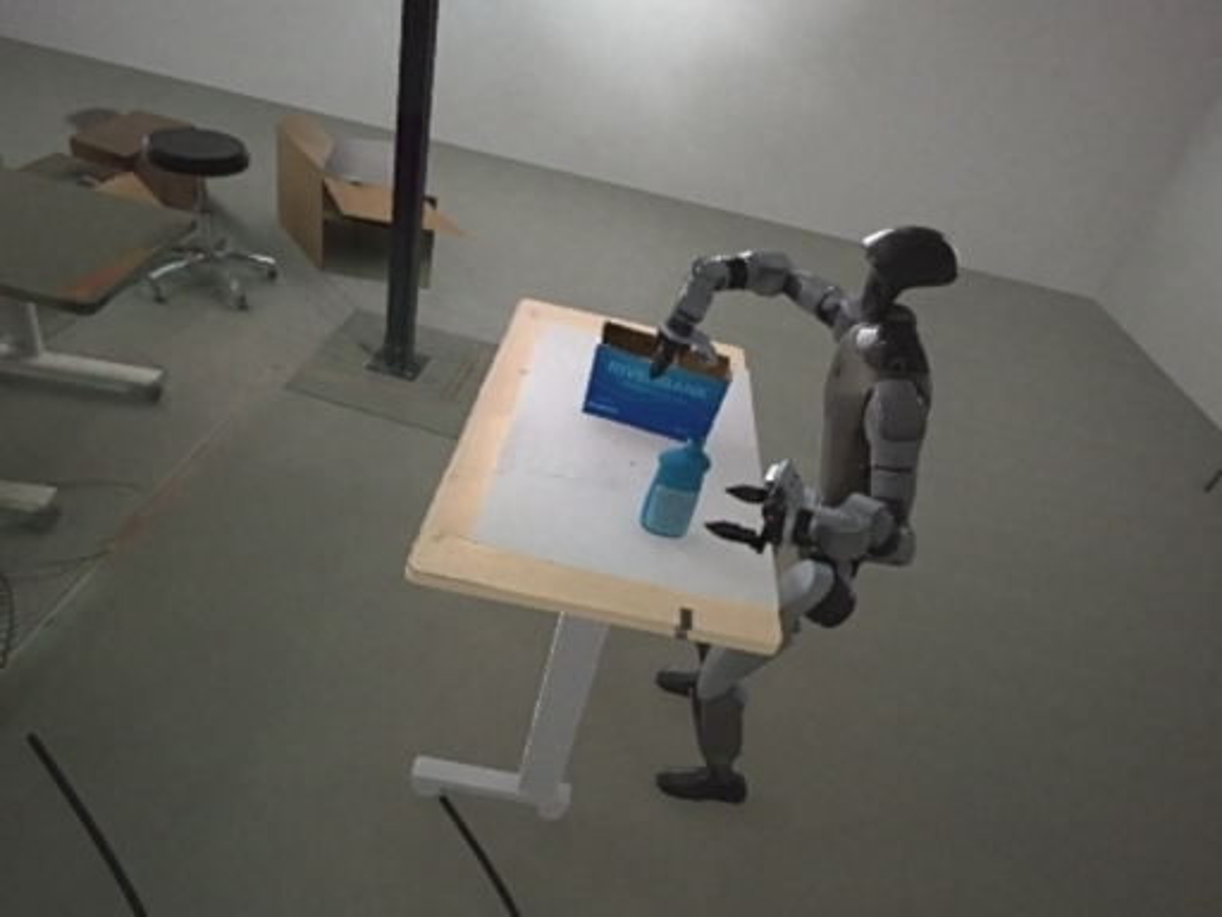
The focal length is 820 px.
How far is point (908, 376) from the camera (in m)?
1.24
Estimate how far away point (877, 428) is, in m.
1.19
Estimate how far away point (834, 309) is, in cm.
144.2
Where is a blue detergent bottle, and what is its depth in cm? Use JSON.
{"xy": [674, 507], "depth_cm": 134.0}
